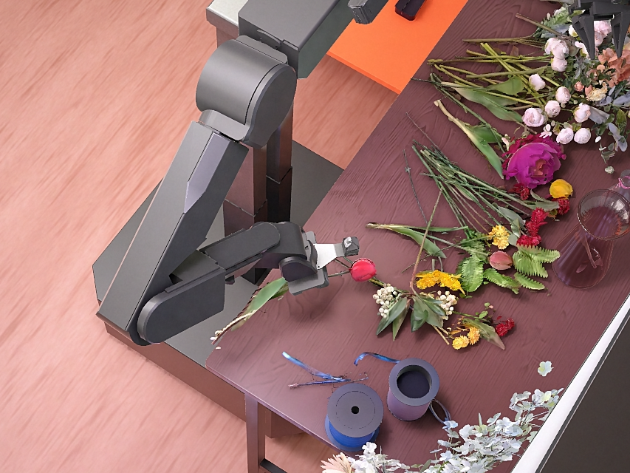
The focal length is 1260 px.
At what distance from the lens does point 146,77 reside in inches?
135.24

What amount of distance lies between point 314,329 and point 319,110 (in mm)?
1219

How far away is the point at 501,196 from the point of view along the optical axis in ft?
7.942

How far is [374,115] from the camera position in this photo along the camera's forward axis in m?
3.409

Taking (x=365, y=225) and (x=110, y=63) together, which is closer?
(x=365, y=225)

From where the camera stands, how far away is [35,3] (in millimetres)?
3527

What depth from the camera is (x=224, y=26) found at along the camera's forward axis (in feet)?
6.679

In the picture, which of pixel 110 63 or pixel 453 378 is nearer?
pixel 453 378

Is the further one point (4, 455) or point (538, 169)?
point (4, 455)

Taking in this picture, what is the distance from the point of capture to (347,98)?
3429mm

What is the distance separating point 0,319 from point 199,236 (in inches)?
54.18

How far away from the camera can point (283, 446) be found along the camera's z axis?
2.999 meters

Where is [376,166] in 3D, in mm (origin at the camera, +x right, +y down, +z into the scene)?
(119, -136, 2457)

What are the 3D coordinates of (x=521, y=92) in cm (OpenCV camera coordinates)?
(40.7, -28.4, 248.4)

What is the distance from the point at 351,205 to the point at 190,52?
1.221 m

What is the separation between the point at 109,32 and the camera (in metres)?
3.494

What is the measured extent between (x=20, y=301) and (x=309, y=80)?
982 mm
